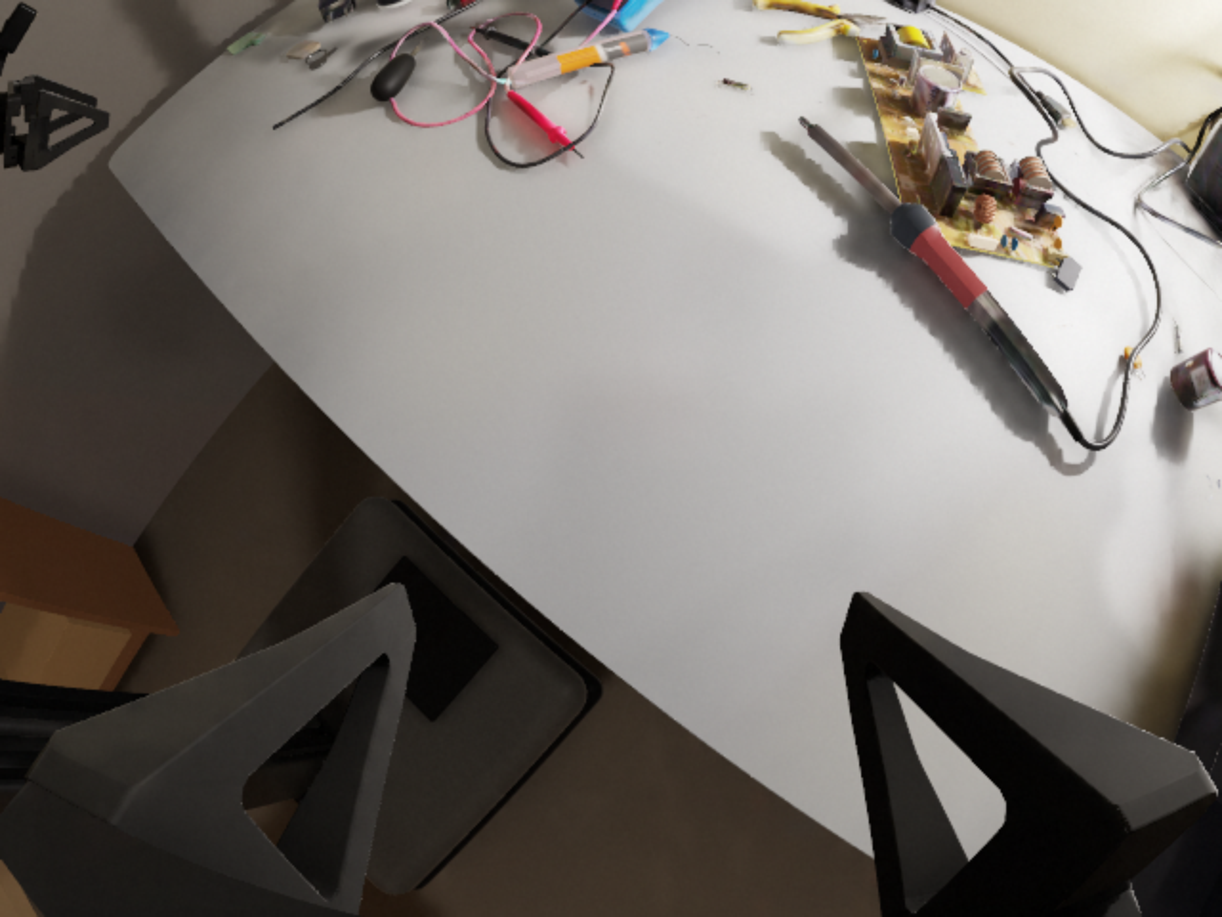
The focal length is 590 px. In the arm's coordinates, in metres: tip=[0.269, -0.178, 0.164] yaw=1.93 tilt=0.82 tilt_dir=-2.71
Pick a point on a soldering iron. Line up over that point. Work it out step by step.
Soldering iron: pixel (1009, 335)
Going straight down, the gripper lands at: (650, 644)
Gap right in the picture ≈ 0.196 m
Gap up in the picture ≈ 0.150 m
Picture right, in the arm's axes = (cos(yaw), sin(yaw)) = (cos(1.93), sin(1.93)) = (-0.352, 0.936)
Picture up, in the arm's axes = (-sin(yaw), cos(yaw)) = (-0.936, -0.352)
Move = gap right × picture right + gap up × picture up = 0.196 × (-0.352, 0.936) + 0.150 × (-0.936, -0.352) = (-0.209, 0.131) m
Goal = tip + move = (0.269, -0.178) + (-0.209, 0.131) = (0.060, -0.047) m
Length of the move = √((-0.209)² + 0.131²) = 0.247 m
Lined up already (within 0.02 m)? 0.247 ≥ 0.02, so no
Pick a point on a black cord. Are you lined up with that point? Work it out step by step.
Black cord: pixel (1037, 148)
Going straight down, the gripper lands at: (650, 644)
Gap right in the picture ≈ 0.279 m
Gap up in the picture ≈ 0.309 m
Picture right, in the arm's axes = (cos(yaw), sin(yaw)) = (cos(1.93), sin(1.93)) = (-0.352, 0.936)
Picture up, in the arm's axes = (-sin(yaw), cos(yaw)) = (-0.936, -0.352)
Move = gap right × picture right + gap up × picture up = 0.279 × (-0.352, 0.936) + 0.309 × (-0.936, -0.352) = (-0.387, 0.152) m
Goal = tip + move = (0.269, -0.178) + (-0.387, 0.152) = (-0.118, -0.026) m
Length of the move = √((-0.387)² + 0.152²) = 0.416 m
Lined up (within 0.02 m)? 0.416 ≥ 0.02, so no
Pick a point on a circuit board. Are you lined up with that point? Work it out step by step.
Circuit board: pixel (976, 213)
Going straight down, the gripper lands at: (650, 644)
Gap right in the picture ≈ 0.211 m
Gap up in the picture ≈ 0.248 m
Picture right, in the arm's axes = (cos(yaw), sin(yaw)) = (cos(1.93), sin(1.93)) = (-0.352, 0.936)
Picture up, in the arm's axes = (-sin(yaw), cos(yaw)) = (-0.936, -0.352)
Move = gap right × picture right + gap up × picture up = 0.211 × (-0.352, 0.936) + 0.248 × (-0.936, -0.352) = (-0.306, 0.110) m
Goal = tip + move = (0.269, -0.178) + (-0.306, 0.110) = (-0.037, -0.068) m
Length of the move = √((-0.306)² + 0.110²) = 0.325 m
Lined up (within 0.02 m)? 0.325 ≥ 0.02, so no
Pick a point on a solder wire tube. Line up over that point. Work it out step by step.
Solder wire tube: pixel (529, 69)
Going straight down, the gripper lands at: (650, 644)
Gap right in the picture ≈ -0.086 m
Gap up in the picture ≈ 0.383 m
Picture right, in the arm's axes = (cos(yaw), sin(yaw)) = (cos(1.93), sin(1.93)) = (-0.352, 0.936)
Picture up, in the arm's axes = (-sin(yaw), cos(yaw)) = (-0.936, -0.352)
Move = gap right × picture right + gap up × picture up = -0.086 × (-0.352, 0.936) + 0.383 × (-0.936, -0.352) = (-0.328, -0.215) m
Goal = tip + move = (0.269, -0.178) + (-0.328, -0.215) = (-0.059, -0.393) m
Length of the move = √((-0.328)² + (-0.215)²) = 0.392 m
Lined up already (within 0.02 m)? 0.392 ≥ 0.02, so no
